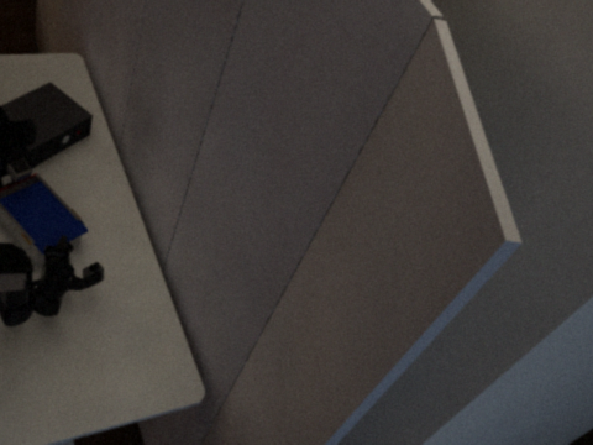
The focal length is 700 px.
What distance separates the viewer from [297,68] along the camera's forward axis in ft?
3.464

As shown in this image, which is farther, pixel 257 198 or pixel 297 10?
pixel 257 198

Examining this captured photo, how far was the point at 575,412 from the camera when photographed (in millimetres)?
1473

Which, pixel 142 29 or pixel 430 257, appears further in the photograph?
pixel 142 29

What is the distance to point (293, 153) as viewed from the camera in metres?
1.105

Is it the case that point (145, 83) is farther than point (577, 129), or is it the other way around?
point (145, 83)

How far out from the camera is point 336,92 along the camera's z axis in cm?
97.7

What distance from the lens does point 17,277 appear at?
4.271 ft

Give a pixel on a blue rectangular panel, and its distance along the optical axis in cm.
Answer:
(35,203), 165.3 cm

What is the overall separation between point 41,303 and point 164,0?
0.697 metres

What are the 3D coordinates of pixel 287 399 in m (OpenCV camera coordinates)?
(-0.015, 0.280, 1.100)

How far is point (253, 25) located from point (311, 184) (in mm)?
295

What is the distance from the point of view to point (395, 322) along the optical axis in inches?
30.27

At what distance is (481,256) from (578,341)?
0.377 metres

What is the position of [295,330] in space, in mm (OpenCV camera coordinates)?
(-1, 172, 1110)

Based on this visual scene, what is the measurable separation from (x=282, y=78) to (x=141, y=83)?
70.5 centimetres

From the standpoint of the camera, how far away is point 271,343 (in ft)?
4.053

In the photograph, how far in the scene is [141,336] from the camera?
160.0 centimetres
